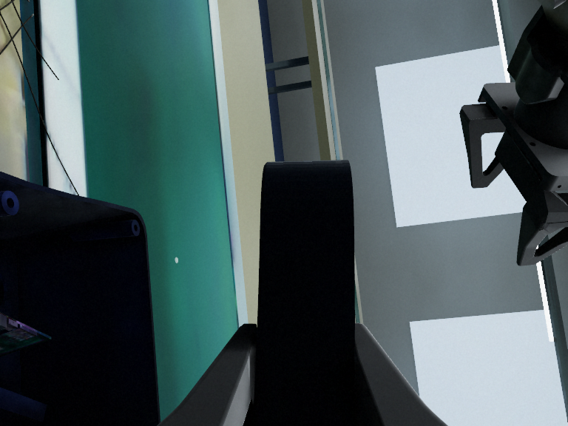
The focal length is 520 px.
Input: Tell me the distance from the viewpoint to the spot at pixel <142, 85>. Answer in centimeters. Roughly is fine. Reply in plain English.
Output: 55 centimeters.
Input: Tell me the distance from the viewpoint to the spot at pixel <186, 41>. Answer in centimeters. Roughly is fine. Reply in plain English.
Output: 71 centimeters.
Input: Tell me the distance from the viewpoint to the spot at pixel <237, 384>. Answer in centimeters. Roughly is fine. Reply in plain English.
Output: 8 centimeters.
Input: Tell me the distance from the viewpoint to the spot at pixel <552, 208>. Answer in centimeters. Roughly is fine. Reply in plain English.
Output: 32 centimeters.
Input: Tell me the distance from the viewpoint to the spot at pixel <280, 322>. Answer in centimeters. Roughly is fine. Reply in plain English.
Output: 10 centimeters.
Input: Tell me the distance from the viewpoint to the spot at pixel <61, 419>. Answer in centimeters. Roughly is fine. Reply in plain English.
Output: 30 centimeters.
